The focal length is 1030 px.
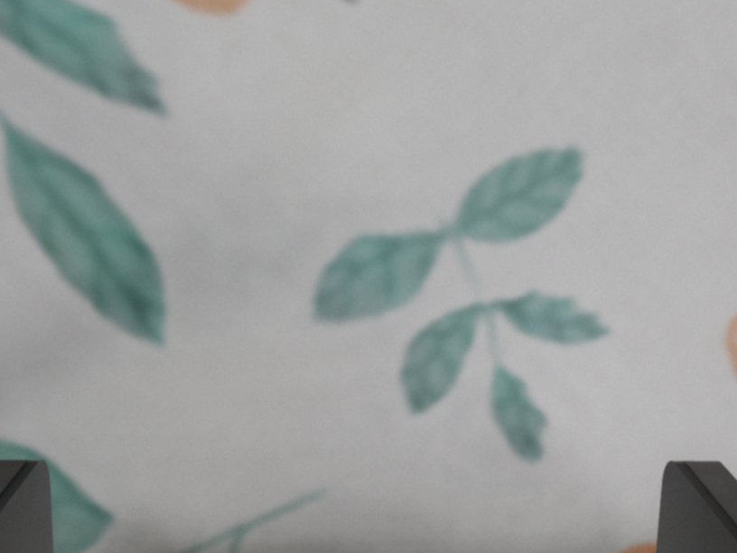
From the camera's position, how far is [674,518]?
0.457 ft

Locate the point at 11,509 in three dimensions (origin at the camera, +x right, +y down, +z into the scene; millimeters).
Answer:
(-43, 28, 127)

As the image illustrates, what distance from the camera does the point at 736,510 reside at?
0.125m

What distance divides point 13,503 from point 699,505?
0.280ft

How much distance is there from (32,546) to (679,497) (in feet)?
0.281

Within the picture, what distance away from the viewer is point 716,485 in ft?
0.433

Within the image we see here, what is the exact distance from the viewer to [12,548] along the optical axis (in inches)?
5.02

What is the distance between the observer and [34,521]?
0.137m

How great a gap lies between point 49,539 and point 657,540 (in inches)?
3.36

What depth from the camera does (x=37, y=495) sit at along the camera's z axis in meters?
0.137

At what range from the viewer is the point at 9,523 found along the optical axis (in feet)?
0.414

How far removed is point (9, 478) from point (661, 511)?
0.088 m

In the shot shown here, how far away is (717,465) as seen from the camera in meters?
0.139

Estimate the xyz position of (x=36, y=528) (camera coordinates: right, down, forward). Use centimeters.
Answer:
(-4.3, 3.3, 13.7)

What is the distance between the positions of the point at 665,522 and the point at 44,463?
0.281 feet

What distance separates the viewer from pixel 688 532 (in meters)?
0.133

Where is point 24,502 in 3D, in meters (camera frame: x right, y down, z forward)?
(-0.043, 0.028, 0.132)
